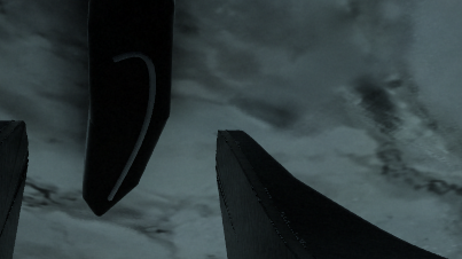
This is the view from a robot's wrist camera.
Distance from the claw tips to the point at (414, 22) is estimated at 7.5 centimeters.
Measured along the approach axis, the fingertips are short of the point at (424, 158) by 2.5 centimeters.
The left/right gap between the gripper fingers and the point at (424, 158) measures 9.2 centimeters right.
